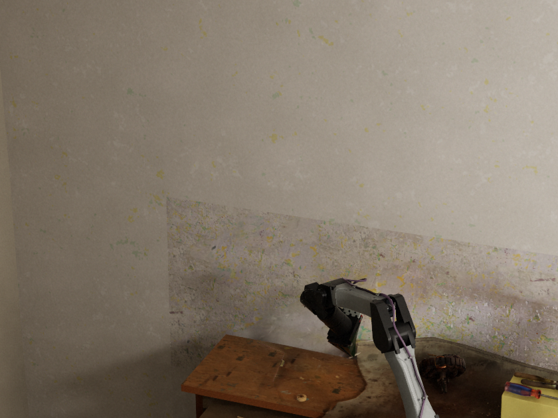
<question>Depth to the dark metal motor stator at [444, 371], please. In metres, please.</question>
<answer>About 3.29 metres</answer>
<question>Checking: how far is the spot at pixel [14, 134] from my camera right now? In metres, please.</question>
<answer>About 3.84 metres</answer>
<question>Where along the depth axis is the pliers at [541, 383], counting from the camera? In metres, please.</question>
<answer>About 3.16 metres</answer>
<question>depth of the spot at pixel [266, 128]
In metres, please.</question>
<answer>About 3.46 metres</answer>
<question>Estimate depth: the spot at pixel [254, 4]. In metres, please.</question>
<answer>About 3.34 metres</answer>
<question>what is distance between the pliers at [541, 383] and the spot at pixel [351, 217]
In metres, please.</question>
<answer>About 0.73 metres</answer>
